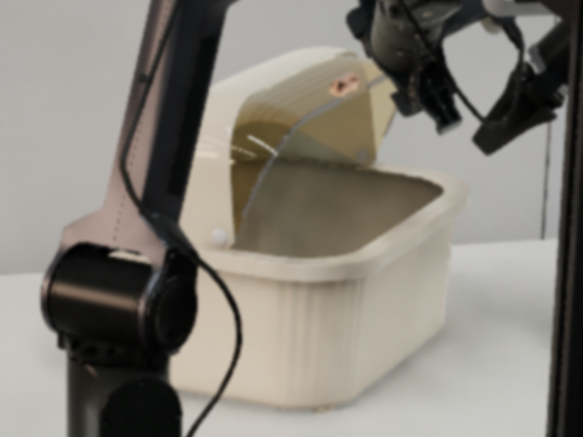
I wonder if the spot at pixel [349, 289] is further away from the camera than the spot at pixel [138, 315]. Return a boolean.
True
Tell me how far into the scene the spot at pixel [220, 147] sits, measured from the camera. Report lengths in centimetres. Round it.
The camera is 230 centimetres from the spot at pixel [220, 147].
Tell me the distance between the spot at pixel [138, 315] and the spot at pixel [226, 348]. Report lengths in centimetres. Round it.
The distance is about 49 centimetres.
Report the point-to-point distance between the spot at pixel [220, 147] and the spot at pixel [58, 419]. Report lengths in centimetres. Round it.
approx 26 centimetres
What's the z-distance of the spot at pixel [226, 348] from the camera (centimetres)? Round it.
Close to 234 centimetres.
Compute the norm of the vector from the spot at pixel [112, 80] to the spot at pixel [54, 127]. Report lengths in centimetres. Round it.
I'd say 7 centimetres.
